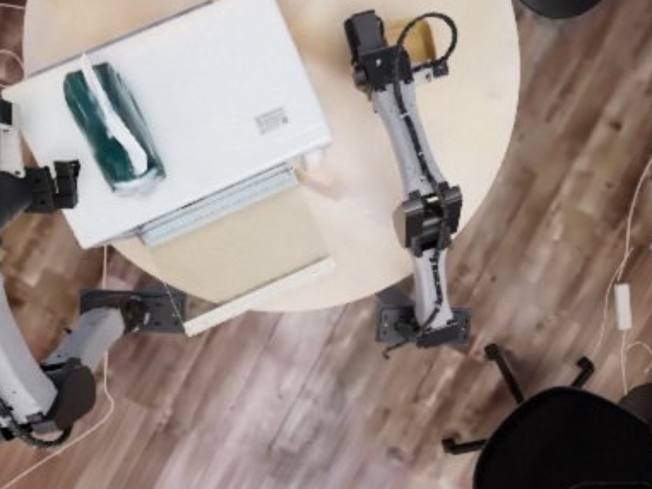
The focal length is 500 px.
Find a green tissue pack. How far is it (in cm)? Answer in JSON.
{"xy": [110, 111], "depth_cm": 63.5}
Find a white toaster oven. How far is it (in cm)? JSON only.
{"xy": [237, 217], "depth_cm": 101.8}
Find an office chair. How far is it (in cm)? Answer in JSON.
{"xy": [558, 450], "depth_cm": 150.7}
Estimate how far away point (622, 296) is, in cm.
193.9
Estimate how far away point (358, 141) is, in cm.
106.3
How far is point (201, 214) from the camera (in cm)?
101.1
